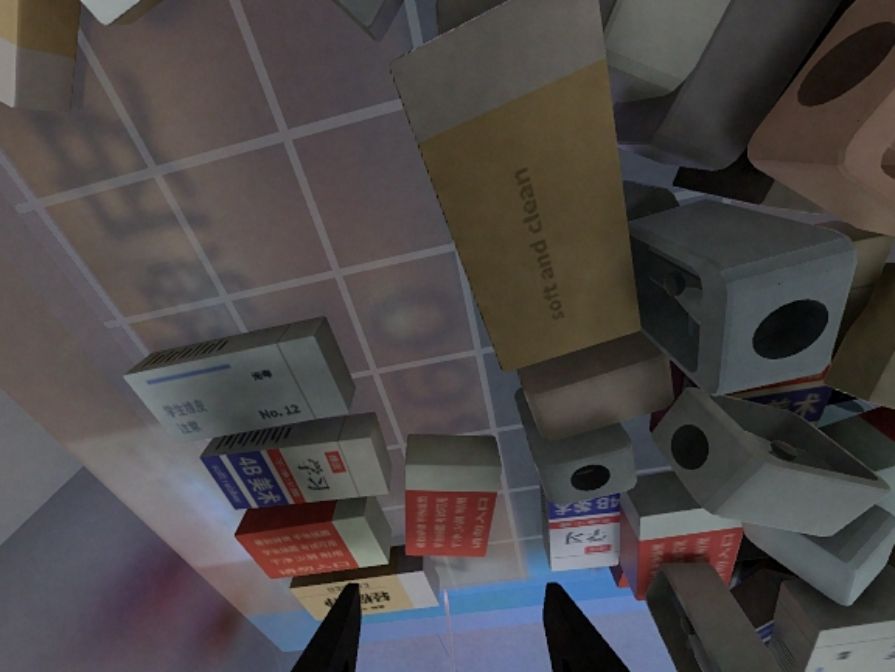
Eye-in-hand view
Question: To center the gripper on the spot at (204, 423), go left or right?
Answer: Left

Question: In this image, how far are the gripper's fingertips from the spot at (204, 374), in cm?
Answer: 9 cm

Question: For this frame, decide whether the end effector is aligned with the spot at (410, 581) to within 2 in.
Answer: Yes

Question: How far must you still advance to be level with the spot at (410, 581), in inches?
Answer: 1 in

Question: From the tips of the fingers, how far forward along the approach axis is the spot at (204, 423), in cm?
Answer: 1 cm

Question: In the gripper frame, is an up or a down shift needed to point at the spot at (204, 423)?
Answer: Up

